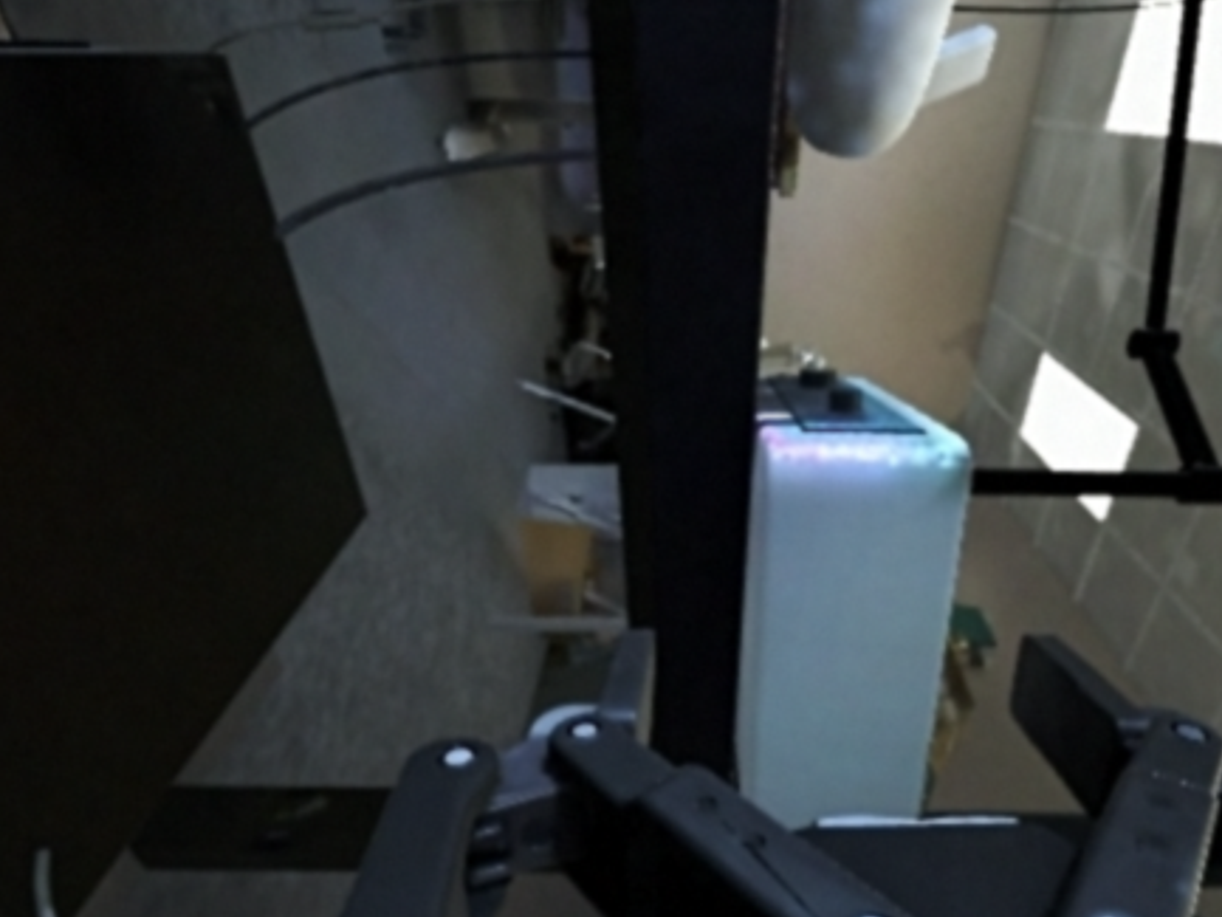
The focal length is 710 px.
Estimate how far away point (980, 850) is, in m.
0.094
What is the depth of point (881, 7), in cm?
14.6
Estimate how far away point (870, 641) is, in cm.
15.8
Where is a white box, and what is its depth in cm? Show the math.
Location: (887, 596)
Endpoints: (745, 594), (953, 607)
Apparent size = sqrt((953 - 745)^2 + (607 - 594)^2) = 208 px
Real size ≈ 4.8 cm
Depth = focal length * real size / apparent size = 710 * 4.8 / 208 = 16.4 cm
